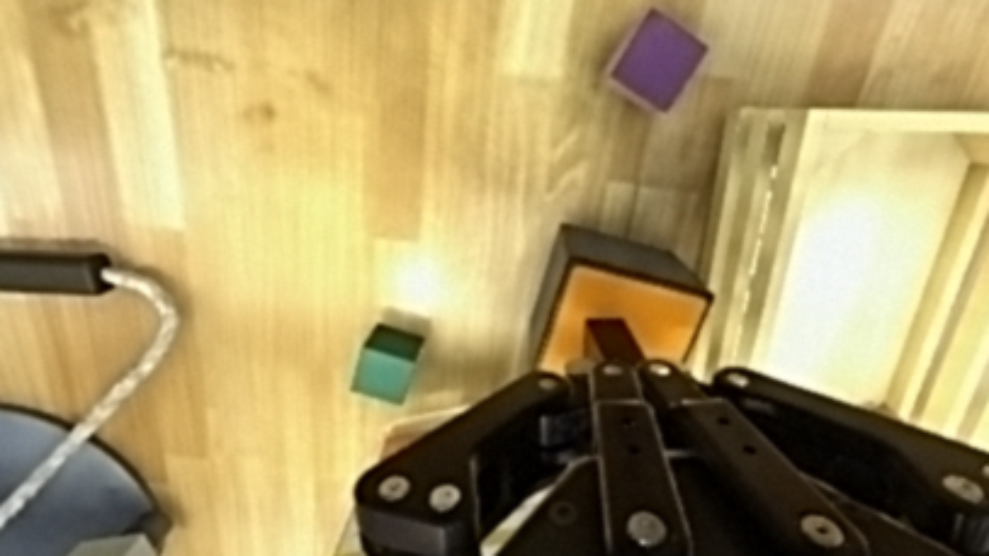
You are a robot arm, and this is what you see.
Q1. Is the wooden crate at x=829, y=253 positioned to the left or right of the gripper in this frame?
A1. right

Q2. If the end effector wanted to touch the purple cube at x=657, y=59, how should it shift along each of its own axes, in inches? Round it.
A2. 1 right, 4 up and 1 forward

Q3. How much should the hand move in the plane perpendicular to the gripper's axis to point right at point x=329, y=426, in inches? Round it.
A3. 5 left and 3 down

